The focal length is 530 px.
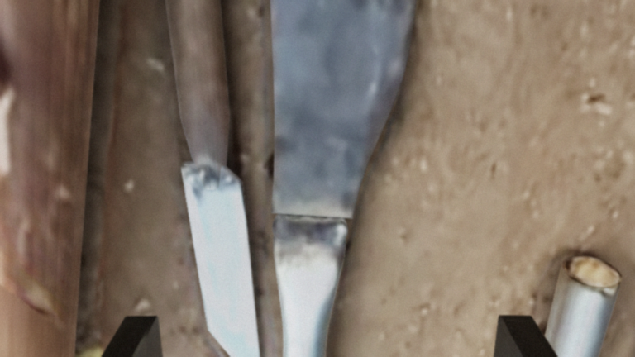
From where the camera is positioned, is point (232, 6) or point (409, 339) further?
point (409, 339)

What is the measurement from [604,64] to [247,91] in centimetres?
18.6

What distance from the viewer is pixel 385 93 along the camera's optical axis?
264 millimetres

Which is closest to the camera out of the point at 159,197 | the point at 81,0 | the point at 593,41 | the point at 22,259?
the point at 81,0

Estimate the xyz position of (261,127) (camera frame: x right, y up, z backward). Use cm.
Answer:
(-3.0, 2.7, -28.5)

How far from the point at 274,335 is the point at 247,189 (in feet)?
0.354

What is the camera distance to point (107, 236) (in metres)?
0.308

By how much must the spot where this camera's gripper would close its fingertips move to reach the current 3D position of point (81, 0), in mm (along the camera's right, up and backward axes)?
(-95, 109, -60)

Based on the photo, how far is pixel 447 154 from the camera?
296mm

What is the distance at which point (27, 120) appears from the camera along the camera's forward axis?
0.214m

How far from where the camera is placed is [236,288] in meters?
0.319

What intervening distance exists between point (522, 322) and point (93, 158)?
0.774 feet

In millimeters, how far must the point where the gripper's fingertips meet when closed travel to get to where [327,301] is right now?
165

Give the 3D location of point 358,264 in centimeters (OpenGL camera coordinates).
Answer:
(2.5, -5.2, -32.6)

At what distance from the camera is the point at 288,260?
302mm

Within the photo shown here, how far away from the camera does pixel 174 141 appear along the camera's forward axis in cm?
28.9

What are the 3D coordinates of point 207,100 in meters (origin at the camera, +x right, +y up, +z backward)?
(-0.053, 0.038, -0.257)

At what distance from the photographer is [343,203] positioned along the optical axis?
0.289m

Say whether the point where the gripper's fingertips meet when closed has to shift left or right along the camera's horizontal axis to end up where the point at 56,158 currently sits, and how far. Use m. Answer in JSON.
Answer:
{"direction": "left", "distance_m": 0.116}

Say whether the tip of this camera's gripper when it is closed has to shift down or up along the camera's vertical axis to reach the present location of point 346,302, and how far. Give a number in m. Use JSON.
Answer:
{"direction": "down", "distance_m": 0.040}

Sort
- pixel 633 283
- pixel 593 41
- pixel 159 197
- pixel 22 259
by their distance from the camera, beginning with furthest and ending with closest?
1. pixel 633 283
2. pixel 159 197
3. pixel 593 41
4. pixel 22 259

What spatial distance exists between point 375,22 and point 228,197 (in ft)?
0.392

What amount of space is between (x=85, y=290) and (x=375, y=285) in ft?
0.587

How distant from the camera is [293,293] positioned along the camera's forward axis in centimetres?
30.8

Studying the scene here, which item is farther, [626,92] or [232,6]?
[626,92]

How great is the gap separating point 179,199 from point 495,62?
0.187 meters

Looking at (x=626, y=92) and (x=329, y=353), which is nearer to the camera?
(x=626, y=92)
